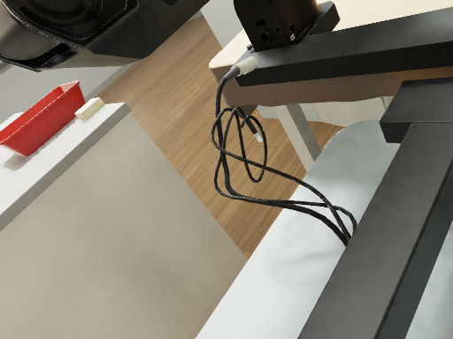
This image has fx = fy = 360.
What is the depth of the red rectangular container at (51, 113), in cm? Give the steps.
True size ~ 23.8 cm
Edges: (7, 149), (81, 91)
Size in the image = sqrt((81 - 7)**2 + (149 - 91)**2) = 94 px
Distance from the camera = focal length * true size / size in the image = 360 * 23.8 / 94 = 91.1 cm
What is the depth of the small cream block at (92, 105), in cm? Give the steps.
True size ~ 7.1 cm
Edges: (79, 118), (100, 99)
Size in the image = sqrt((100 - 79)**2 + (118 - 99)**2) = 28 px
Distance from the camera = focal length * true size / size in the image = 360 * 7.1 / 28 = 91.3 cm
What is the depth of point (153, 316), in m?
0.95
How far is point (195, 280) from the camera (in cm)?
103.8
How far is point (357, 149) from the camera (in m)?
0.46
